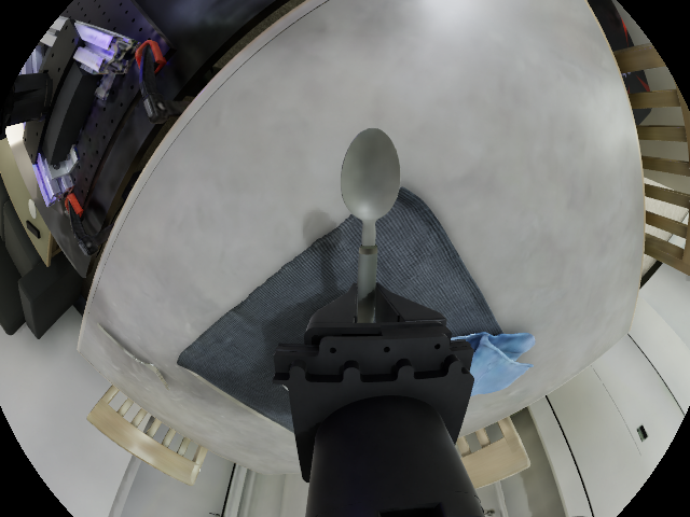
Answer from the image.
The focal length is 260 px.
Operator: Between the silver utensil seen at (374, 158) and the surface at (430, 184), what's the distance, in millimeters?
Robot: 105 millimeters
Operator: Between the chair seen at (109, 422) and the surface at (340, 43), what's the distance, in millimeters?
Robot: 1046 millimeters
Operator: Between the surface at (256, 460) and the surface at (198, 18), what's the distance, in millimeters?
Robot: 972 millimeters
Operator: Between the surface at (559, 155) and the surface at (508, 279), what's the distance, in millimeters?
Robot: 150 millimeters
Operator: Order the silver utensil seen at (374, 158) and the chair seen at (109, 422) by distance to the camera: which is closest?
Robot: The silver utensil
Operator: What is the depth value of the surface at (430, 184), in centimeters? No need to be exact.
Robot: 21 centimeters
